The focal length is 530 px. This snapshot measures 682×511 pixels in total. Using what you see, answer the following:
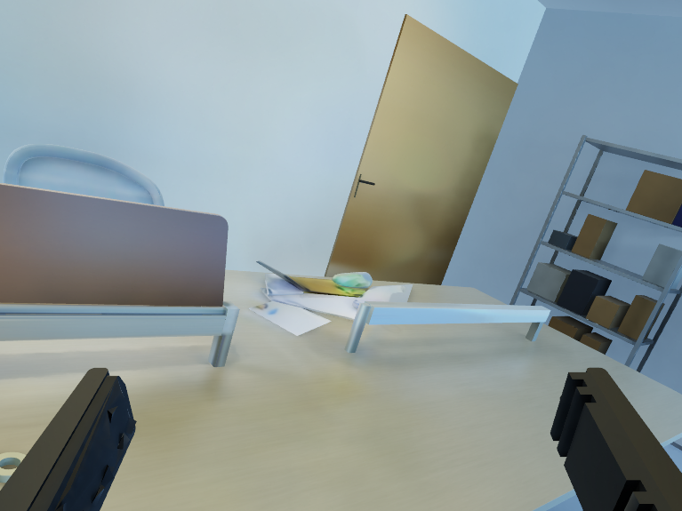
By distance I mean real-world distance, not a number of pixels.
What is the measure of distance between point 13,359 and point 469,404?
985mm

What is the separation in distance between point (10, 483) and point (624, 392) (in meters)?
2.023

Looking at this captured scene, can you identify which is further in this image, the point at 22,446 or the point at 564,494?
the point at 564,494

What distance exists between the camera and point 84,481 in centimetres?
8.1

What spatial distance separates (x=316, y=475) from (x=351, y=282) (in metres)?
1.104

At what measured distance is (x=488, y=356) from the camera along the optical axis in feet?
5.528

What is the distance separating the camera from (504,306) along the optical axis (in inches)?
72.18

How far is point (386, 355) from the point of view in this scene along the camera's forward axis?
1426 millimetres

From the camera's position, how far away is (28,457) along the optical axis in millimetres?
78

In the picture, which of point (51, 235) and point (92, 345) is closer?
point (51, 235)

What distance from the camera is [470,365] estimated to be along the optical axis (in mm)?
1554

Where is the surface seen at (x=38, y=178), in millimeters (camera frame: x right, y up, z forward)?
(-940, 230, 1679)

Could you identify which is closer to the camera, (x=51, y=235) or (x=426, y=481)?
(x=51, y=235)

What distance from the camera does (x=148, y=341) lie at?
1.102 metres

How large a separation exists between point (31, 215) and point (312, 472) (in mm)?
583

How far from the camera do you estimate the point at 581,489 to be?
8.7 centimetres

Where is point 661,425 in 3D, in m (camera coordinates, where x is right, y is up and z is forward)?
(0.986, -0.527, 1.556)
